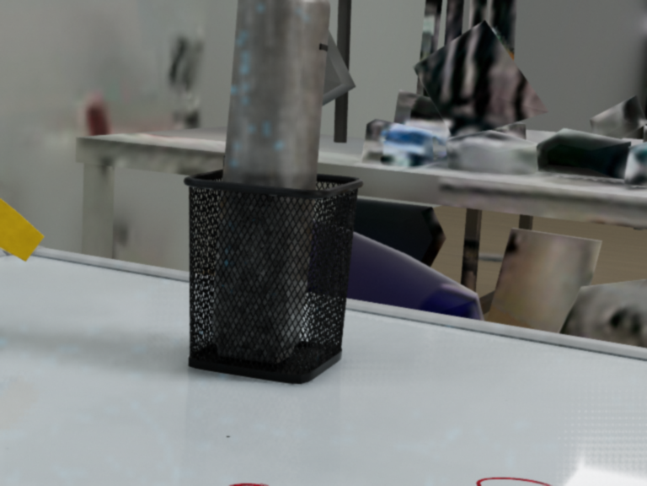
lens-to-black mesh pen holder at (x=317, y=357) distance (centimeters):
65
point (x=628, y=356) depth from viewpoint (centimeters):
74
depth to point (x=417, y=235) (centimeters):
233
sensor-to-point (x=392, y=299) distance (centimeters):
210
